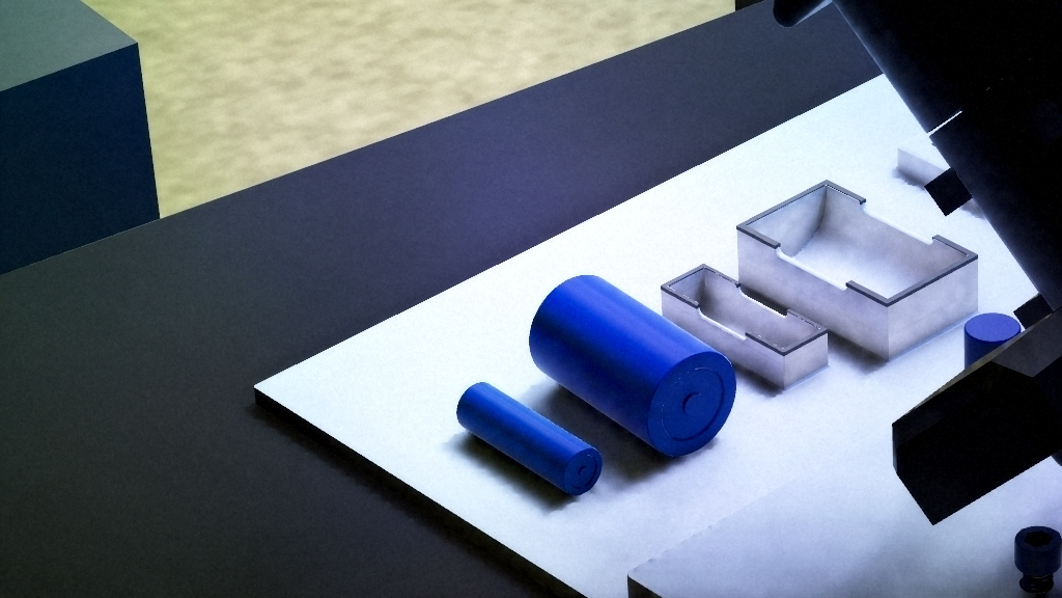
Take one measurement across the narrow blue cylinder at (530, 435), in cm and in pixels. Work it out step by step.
Physical size ≈ 1.5 cm
Opposite edges: (515, 460), (543, 416)
Size in pixels = sqrt((543 - 515)^2 + (460 - 416)^2) = 52 px
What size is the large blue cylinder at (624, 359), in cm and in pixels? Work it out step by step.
Physical size ≈ 6.6 cm
Opposite edges: (541, 303), (723, 425)
Size in pixels = sqrt((723 - 541)^2 + (425 - 303)^2) = 219 px
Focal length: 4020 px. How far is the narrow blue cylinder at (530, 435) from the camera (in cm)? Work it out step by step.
Distance = focal length * physical size / size in pixels = 4020 * 1.5 / 52 = 116.0 cm
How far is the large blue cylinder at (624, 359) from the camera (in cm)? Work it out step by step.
Distance = focal length * physical size / size in pixels = 4020 * 6.6 / 219 = 121.2 cm
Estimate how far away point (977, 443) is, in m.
1.002
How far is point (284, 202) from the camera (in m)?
1.315
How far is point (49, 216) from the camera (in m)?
1.430
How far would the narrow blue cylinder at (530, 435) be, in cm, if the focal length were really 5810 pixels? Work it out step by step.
Distance = focal length * physical size / size in pixels = 5810 * 1.5 / 52 = 167.6 cm
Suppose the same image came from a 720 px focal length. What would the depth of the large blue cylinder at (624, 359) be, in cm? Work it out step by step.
Distance = focal length * physical size / size in pixels = 720 * 6.6 / 219 = 21.7 cm
